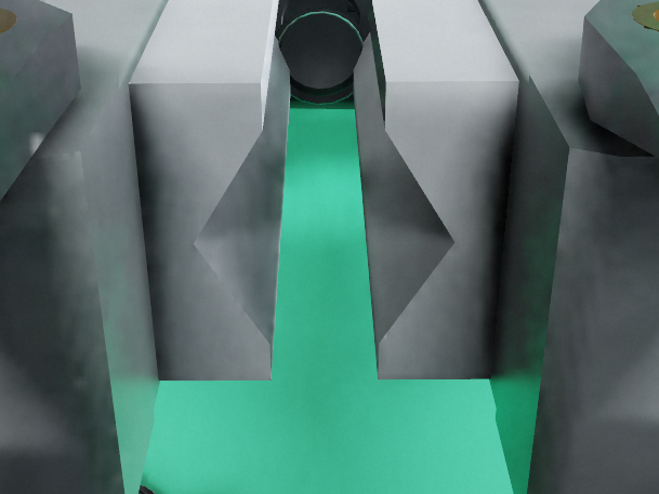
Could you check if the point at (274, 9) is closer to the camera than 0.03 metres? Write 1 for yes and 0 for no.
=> 0
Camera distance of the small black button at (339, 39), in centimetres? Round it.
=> 11 centimetres
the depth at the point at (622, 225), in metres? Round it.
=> 0.05 metres
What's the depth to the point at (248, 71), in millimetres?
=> 56 millimetres
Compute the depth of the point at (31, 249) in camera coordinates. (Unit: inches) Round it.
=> 2 inches
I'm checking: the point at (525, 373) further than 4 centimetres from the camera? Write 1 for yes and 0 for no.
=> 1
